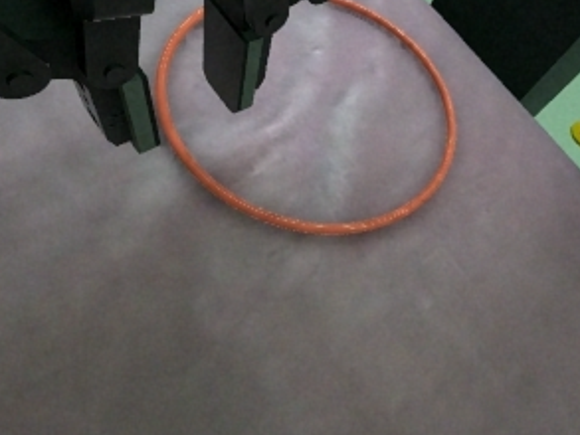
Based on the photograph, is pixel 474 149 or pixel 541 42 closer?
pixel 474 149

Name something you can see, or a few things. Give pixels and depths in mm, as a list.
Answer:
- orange ring [418,202]: 201 mm

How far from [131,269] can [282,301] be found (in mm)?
55

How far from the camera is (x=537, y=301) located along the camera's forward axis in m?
0.20

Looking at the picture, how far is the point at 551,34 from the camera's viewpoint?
13.54 inches

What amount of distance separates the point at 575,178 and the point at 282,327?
0.18 metres

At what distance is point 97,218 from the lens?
0.601 ft

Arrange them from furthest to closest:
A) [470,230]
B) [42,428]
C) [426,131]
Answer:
[426,131], [470,230], [42,428]

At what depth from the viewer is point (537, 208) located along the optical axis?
0.709ft

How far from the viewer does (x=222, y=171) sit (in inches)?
7.82

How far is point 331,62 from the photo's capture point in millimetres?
233

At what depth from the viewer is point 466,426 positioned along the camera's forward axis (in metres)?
0.17

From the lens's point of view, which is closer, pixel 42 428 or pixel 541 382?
pixel 42 428

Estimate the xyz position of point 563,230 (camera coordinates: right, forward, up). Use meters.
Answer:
(0.140, 0.213, -0.007)

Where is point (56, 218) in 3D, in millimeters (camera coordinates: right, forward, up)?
(-81, 181, 0)

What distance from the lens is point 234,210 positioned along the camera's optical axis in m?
0.19

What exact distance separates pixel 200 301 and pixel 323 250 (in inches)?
2.00

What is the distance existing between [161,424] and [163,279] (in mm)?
47
